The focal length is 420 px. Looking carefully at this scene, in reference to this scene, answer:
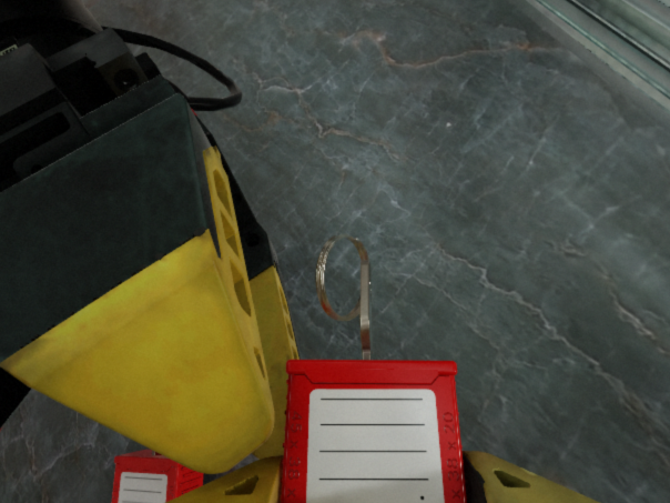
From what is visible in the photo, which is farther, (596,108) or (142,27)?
(142,27)

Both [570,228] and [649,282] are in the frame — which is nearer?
[649,282]

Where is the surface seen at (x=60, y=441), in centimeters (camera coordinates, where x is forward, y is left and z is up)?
(25.0, 16.2, -11.2)

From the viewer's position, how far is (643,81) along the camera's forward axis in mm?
236

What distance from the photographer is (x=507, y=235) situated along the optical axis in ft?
0.658

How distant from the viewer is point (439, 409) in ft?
0.290

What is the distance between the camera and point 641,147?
0.636 ft

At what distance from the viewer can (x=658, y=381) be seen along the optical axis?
0.511 ft

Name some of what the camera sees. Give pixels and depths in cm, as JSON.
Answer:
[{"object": "silver key", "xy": [366, 287], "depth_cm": 10.0}]

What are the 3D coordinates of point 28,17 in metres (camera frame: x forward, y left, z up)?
(0.140, 0.100, 0.077)

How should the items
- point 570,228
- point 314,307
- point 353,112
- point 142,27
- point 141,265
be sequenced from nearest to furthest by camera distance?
point 141,265 < point 570,228 < point 314,307 < point 353,112 < point 142,27

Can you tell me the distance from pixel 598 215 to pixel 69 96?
0.668 ft

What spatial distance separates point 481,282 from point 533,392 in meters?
0.051

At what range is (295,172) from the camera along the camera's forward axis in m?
0.269

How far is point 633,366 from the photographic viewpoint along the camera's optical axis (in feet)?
0.526

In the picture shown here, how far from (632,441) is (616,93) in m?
0.163

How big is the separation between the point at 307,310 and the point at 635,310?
14.7cm

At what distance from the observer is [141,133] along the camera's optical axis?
80 millimetres
